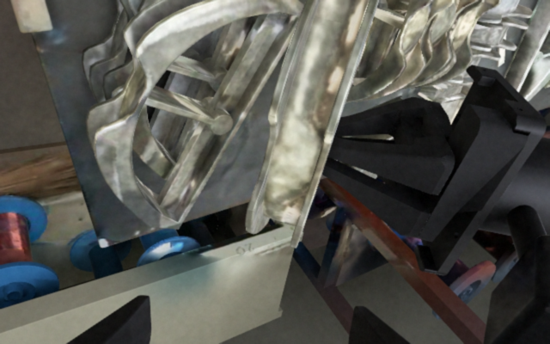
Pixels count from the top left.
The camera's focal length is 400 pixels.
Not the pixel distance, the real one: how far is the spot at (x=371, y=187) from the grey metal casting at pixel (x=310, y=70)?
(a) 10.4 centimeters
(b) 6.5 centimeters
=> b
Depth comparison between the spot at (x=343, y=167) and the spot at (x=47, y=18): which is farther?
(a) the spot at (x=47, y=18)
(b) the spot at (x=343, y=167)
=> a
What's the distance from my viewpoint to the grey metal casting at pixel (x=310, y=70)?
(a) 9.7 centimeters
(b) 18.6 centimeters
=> b
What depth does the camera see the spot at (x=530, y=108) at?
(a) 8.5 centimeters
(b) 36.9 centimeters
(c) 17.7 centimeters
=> c
